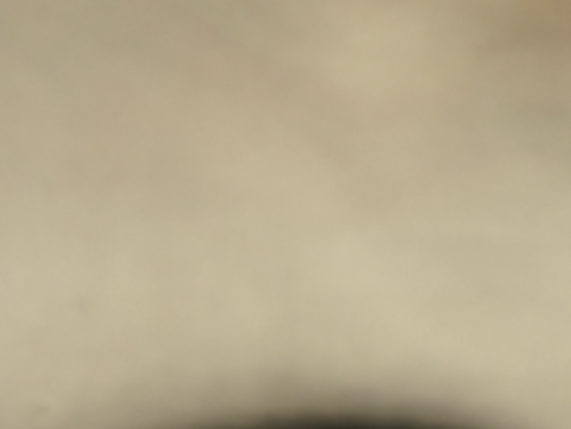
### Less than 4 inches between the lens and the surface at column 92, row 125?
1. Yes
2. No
2

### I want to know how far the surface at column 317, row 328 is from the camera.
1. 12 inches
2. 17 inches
1

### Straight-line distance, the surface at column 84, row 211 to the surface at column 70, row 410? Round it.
3 inches.

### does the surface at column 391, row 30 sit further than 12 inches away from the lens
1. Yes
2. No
2

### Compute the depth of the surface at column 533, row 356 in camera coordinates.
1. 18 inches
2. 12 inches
2

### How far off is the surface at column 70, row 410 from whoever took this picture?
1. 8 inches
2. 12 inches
2

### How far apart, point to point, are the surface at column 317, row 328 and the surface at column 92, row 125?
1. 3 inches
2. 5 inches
1

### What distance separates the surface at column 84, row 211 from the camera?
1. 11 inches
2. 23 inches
1

